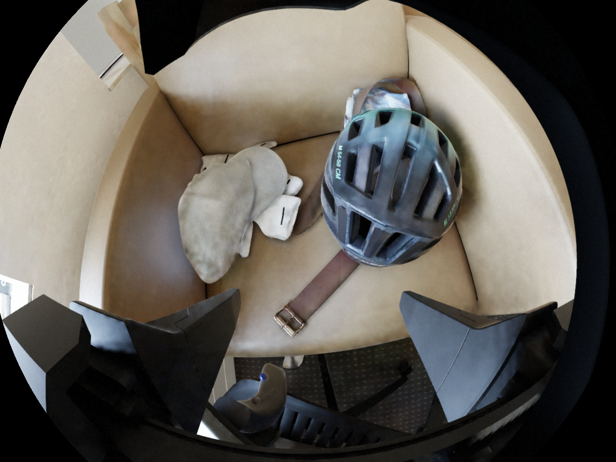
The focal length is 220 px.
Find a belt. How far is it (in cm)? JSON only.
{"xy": [299, 306], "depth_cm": 35.6}
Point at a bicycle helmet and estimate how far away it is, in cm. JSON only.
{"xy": [429, 216], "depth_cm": 23.2}
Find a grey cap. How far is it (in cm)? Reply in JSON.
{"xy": [239, 185], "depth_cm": 38.1}
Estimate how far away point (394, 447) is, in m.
0.03
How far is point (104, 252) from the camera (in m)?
0.21
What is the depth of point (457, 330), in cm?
6.4
